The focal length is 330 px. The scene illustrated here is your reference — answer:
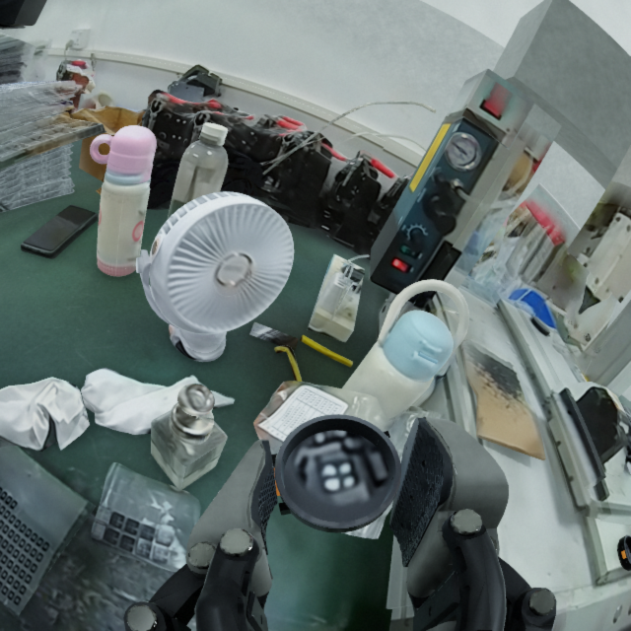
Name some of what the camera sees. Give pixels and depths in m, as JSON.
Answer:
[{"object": "white cloth", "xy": [56, 400], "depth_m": 0.236}, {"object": "clear glass bottle", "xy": [177, 461], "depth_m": 0.220}, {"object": "black round shallow cup", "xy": [335, 489], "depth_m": 0.112}, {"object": "white desk fan", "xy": [213, 265], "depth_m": 0.286}, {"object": "stained cardboard scrap", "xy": [497, 419], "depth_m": 0.269}]

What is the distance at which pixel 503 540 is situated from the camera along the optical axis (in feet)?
0.571

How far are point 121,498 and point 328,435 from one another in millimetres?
224

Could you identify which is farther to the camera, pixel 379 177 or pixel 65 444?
pixel 379 177

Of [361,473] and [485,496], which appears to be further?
[361,473]

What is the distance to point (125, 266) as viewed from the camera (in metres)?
0.414

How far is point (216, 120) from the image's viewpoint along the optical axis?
0.540 meters

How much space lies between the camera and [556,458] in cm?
27.6

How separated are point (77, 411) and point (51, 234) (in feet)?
1.152

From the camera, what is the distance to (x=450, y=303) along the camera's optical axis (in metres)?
0.462

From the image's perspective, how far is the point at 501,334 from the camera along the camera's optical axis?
0.466 meters

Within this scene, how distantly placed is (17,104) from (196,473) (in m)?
0.657

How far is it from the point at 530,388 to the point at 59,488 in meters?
0.549

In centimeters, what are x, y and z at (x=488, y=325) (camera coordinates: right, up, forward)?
(27.4, -1.6, 46.7)

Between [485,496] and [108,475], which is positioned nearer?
[485,496]

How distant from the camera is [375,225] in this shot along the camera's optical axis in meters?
0.828

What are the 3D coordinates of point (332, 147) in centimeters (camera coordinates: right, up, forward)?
(4.6, 44.7, 79.1)

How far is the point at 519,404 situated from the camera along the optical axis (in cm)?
31.1
